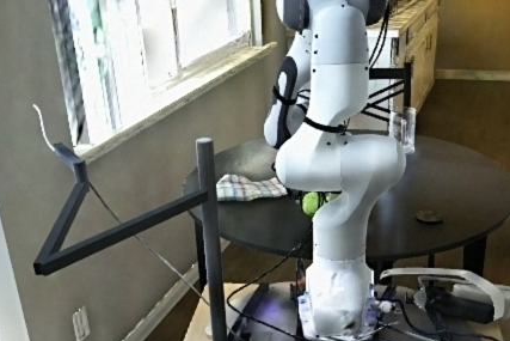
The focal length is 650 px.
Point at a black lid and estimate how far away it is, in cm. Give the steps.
Pixel: (436, 215)
Edge pixels: (415, 217), (444, 217)
Apparent size = 444 - 415 = 29 px
True size: about 7.7 cm
Distance from the camera = focal length * true size / apparent size = 650 * 7.7 / 29 = 172.6 cm
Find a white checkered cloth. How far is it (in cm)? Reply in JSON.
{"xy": [223, 187], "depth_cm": 203.8}
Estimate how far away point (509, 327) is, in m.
2.626
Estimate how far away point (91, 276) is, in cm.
230.3
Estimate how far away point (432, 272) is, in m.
1.379
